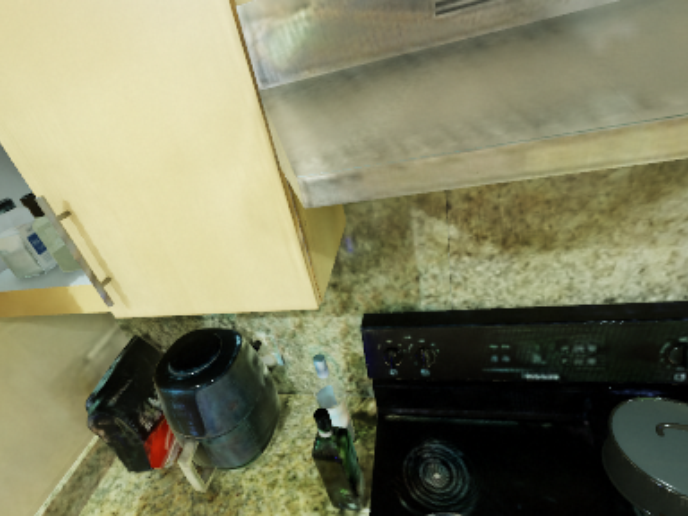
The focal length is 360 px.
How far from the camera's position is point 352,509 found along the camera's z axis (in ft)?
2.753

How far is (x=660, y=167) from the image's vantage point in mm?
674

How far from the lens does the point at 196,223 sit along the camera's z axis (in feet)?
1.656

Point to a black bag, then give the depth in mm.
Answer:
(133, 430), 954 mm

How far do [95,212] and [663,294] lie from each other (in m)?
1.079

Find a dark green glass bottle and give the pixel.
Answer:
(337, 473)

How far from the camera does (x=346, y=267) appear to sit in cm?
87.3

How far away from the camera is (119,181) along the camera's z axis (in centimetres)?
48.5

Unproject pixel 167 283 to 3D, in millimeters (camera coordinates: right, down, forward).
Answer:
(-300, 44, 579)

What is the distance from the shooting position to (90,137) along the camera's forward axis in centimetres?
45.4

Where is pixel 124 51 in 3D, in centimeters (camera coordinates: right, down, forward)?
(-25.4, -23.8, 39.1)

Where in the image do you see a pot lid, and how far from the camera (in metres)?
(647, 439), 0.722 metres

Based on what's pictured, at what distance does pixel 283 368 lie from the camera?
1.107 m

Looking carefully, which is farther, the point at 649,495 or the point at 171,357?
the point at 171,357

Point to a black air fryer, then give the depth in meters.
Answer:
[192, 387], 0.822 meters

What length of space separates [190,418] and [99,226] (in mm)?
543

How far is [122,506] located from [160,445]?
0.165 metres

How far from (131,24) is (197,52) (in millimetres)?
79

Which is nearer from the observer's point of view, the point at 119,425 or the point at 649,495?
the point at 649,495

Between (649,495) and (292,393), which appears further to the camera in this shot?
(292,393)

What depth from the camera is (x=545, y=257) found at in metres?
0.792
